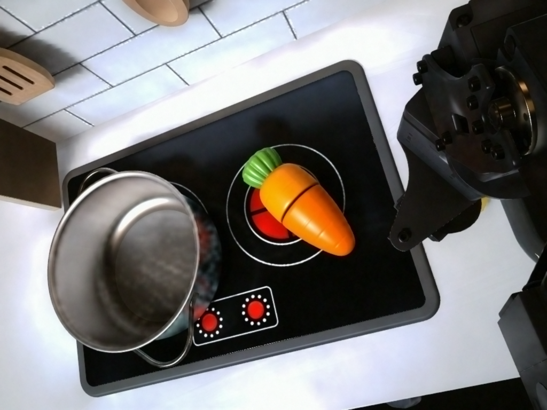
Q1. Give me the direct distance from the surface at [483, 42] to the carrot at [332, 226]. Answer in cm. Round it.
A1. roughly 17 cm

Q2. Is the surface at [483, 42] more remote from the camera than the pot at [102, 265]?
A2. no

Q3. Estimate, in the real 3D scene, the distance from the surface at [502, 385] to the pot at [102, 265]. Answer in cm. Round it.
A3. roughly 68 cm

